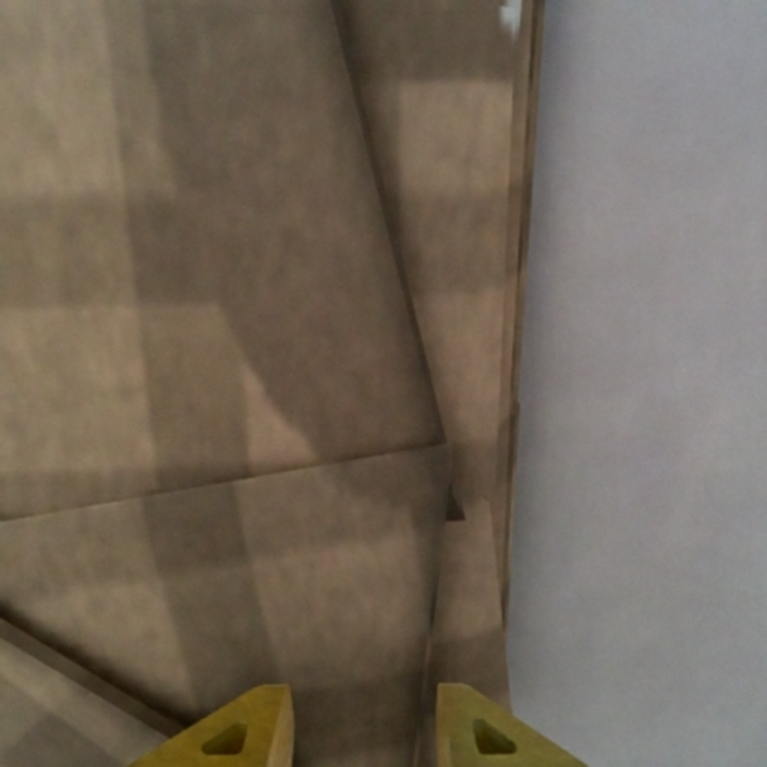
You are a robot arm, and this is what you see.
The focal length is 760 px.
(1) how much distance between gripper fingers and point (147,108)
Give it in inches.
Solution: 3.5 in.
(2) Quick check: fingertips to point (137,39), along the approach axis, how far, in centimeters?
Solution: 4.4 cm.
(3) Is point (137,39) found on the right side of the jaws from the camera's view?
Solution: No.
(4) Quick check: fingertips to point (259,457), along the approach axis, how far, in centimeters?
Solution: 2.7 cm.
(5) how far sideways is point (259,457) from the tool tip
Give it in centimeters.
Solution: Left 1.6 cm.
